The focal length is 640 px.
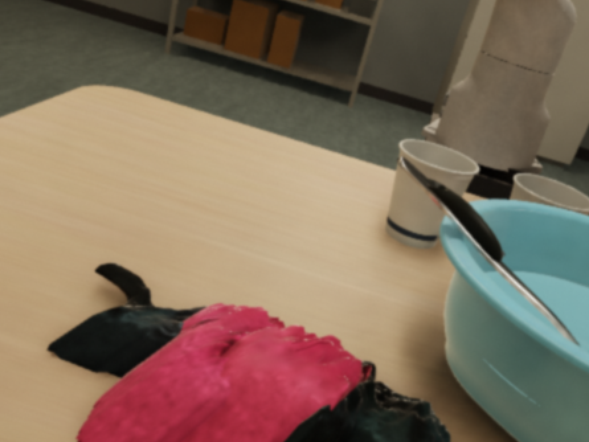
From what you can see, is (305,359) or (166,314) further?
(166,314)

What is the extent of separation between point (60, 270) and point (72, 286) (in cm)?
2.0

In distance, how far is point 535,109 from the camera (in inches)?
34.90

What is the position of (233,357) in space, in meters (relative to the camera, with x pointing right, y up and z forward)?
(-0.032, -0.073, 0.340)

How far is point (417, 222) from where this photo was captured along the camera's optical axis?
60.5 cm

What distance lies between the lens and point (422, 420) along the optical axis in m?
0.338

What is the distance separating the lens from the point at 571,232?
511mm

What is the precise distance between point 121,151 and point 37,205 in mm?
154

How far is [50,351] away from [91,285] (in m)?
0.076

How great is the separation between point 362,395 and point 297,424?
2.09 inches

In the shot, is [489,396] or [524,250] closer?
[489,396]

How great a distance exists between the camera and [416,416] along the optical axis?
33.9 cm

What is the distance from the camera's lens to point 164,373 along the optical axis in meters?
0.331

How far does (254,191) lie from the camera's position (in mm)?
648

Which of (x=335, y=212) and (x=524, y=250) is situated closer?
(x=524, y=250)

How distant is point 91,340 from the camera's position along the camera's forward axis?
36.7 centimetres

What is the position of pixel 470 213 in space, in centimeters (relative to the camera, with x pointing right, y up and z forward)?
(11.2, 0.4, 40.3)
